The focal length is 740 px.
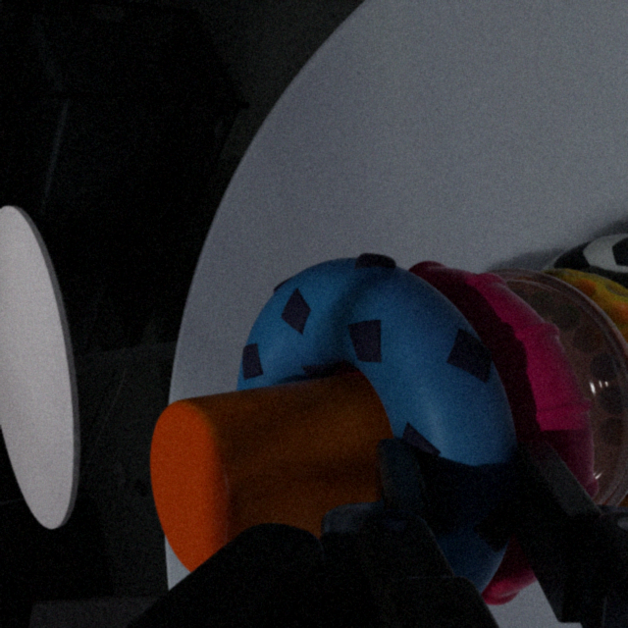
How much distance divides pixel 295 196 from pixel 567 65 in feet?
0.65

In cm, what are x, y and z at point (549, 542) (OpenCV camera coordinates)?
(4.4, 4.3, 14.0)

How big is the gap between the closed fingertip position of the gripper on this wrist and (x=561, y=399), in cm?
3.2

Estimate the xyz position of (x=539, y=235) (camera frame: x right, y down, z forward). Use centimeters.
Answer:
(9.5, -3.3, 31.3)

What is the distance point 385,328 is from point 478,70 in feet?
0.67

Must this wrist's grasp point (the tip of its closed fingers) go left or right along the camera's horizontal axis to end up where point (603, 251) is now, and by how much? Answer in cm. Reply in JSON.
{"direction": "right", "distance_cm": 7.0}

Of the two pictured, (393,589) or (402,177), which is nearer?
(393,589)

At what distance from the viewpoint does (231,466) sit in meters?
0.15

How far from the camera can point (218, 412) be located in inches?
6.32

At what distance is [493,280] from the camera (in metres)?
0.20

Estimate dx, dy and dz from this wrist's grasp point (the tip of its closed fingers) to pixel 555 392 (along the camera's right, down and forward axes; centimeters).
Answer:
(2.4, -1.8, 0.8)

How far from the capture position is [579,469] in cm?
17.5

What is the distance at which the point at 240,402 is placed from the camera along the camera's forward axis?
0.17 m

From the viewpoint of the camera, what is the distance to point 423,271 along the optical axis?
0.21 metres

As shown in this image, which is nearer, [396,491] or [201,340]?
[396,491]

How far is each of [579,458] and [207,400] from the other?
88 millimetres

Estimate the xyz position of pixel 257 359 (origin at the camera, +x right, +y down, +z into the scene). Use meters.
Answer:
(-0.016, 0.013, 0.206)

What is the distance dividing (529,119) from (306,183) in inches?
6.49

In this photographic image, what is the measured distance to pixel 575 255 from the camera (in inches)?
10.74

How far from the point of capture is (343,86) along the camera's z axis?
1.333 ft

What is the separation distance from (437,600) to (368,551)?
22 mm

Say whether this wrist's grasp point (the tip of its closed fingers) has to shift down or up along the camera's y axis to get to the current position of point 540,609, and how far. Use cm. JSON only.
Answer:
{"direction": "down", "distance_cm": 9.7}

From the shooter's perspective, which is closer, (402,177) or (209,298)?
(402,177)

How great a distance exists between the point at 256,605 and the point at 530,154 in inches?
10.01

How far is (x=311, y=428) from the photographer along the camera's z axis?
0.17 metres

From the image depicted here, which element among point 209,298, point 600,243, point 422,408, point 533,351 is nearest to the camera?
point 422,408

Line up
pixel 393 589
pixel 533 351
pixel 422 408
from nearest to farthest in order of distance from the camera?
pixel 393 589 → pixel 422 408 → pixel 533 351
